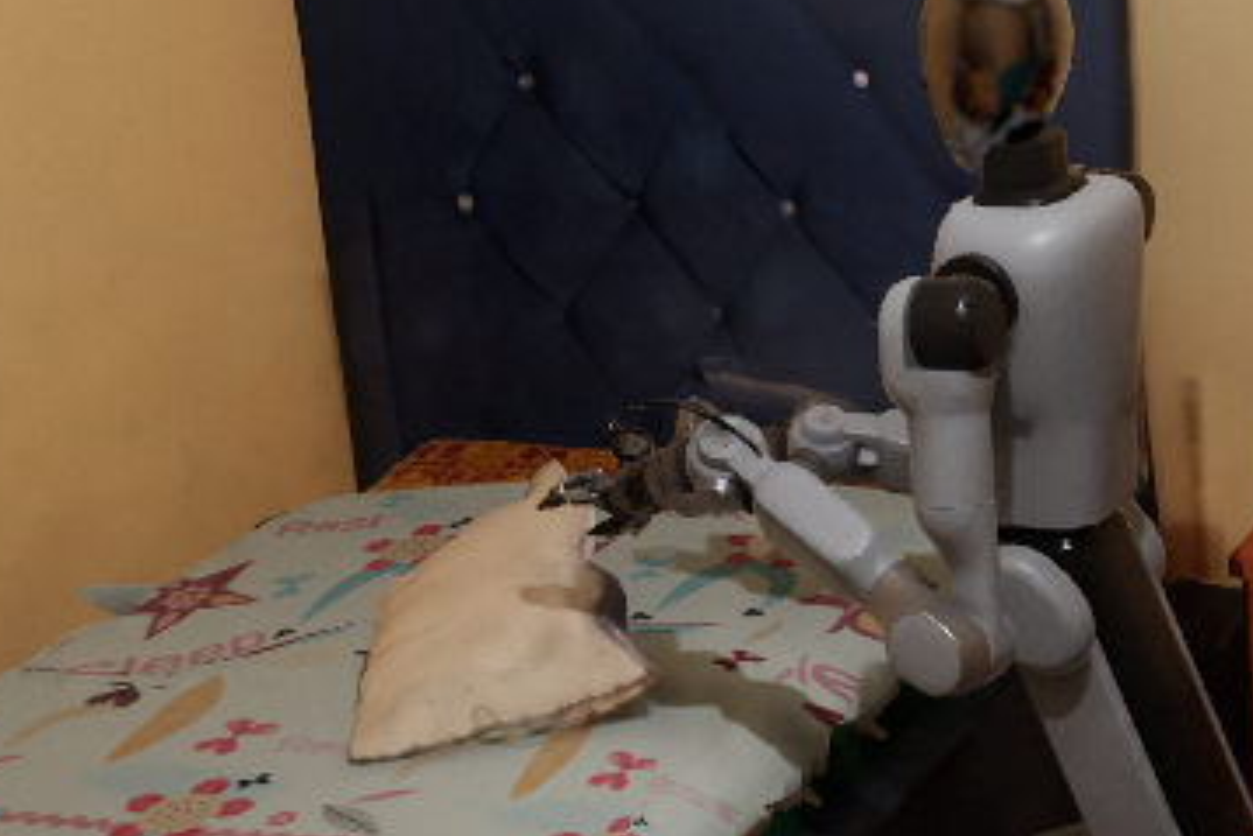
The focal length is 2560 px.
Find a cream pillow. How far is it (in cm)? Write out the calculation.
Location: (453, 645)
Edges: (357, 678), (610, 573)
Span in pixels = sqrt((610 - 357)^2 + (678 - 573)^2) = 274 px
Actual span: about 33.5 cm
Distance = focal length * actual span / span in pixels = 2560 * 33.5 / 274 = 313.0 cm
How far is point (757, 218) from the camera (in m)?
3.972
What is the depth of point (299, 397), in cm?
429.3
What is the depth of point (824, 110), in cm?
385.8
